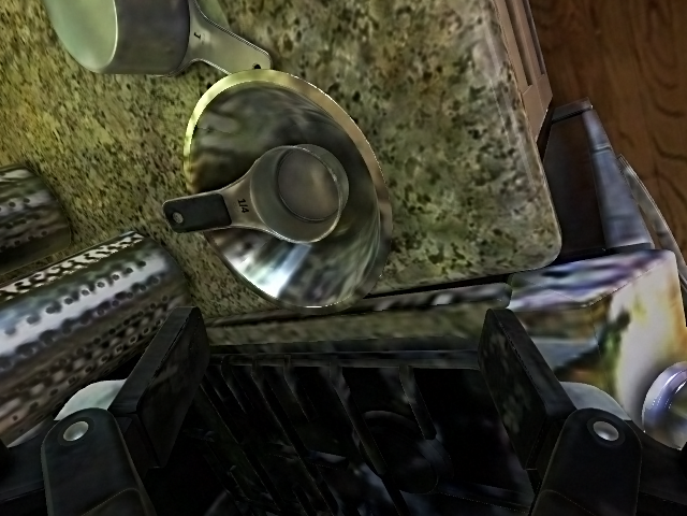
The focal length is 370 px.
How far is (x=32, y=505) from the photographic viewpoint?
0.218 feet

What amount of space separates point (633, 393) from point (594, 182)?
21.6 centimetres

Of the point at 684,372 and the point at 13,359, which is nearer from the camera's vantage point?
the point at 684,372

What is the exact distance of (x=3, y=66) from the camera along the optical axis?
1.206 ft

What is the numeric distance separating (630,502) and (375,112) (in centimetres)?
19.5

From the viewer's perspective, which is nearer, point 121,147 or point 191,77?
point 191,77

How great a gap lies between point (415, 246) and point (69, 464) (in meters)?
0.200

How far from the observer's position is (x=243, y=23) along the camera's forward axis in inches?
8.77

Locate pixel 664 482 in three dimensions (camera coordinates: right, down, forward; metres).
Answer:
(0.058, 0.040, 0.066)

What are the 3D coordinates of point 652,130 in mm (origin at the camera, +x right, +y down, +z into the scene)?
(718, -296, 850)

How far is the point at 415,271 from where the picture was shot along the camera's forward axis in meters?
0.242

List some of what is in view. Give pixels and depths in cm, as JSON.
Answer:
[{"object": "cast iron stove grates", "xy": [461, 360], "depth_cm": 22.3}, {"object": "small metal measuring cup", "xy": [291, 194], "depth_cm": 24.5}]

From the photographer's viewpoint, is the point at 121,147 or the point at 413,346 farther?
the point at 121,147

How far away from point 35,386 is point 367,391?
25.2cm

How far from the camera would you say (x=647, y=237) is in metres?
0.219

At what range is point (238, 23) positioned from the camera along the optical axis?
224 millimetres

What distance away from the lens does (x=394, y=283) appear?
0.255m

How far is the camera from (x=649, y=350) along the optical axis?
0.644 feet
